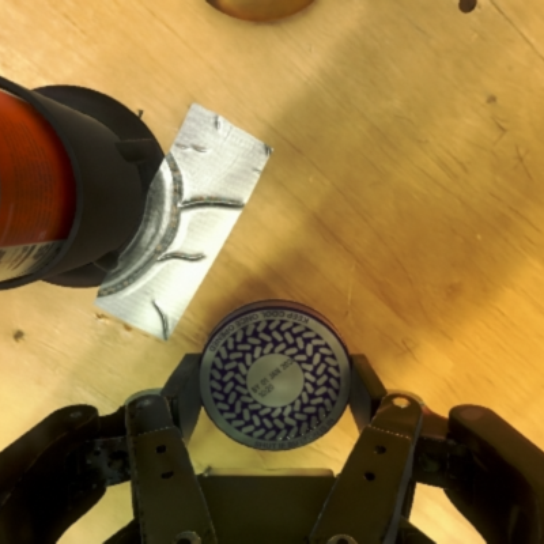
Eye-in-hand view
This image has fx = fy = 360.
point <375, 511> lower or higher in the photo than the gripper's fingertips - Lower.
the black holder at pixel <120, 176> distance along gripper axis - 0.6 inches.
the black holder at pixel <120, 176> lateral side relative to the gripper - Left.
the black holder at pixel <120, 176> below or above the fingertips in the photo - Above.
